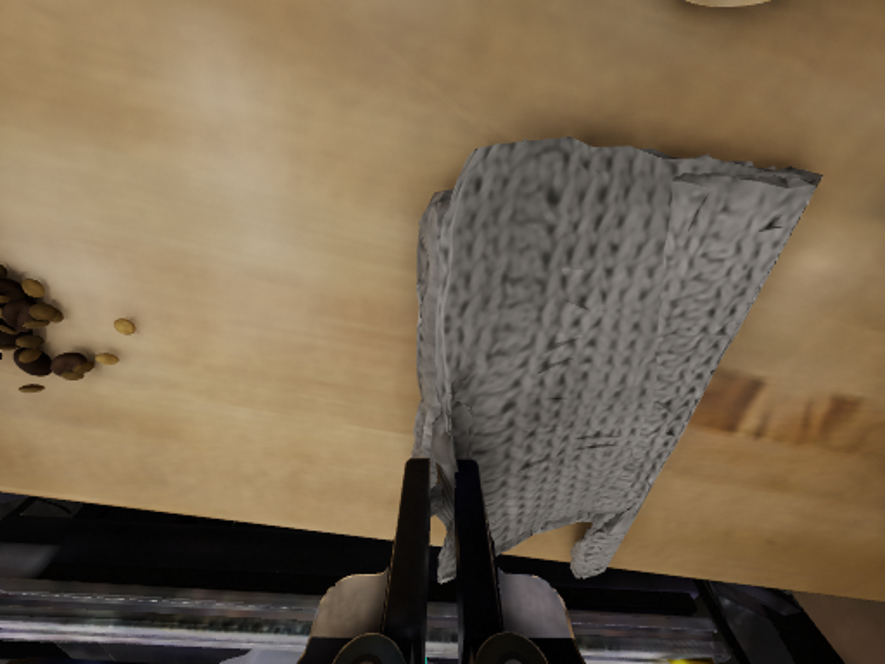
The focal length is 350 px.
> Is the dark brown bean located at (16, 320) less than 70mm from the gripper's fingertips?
Nope
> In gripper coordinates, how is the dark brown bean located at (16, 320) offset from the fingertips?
Left 124mm, up 38mm, forward 25mm
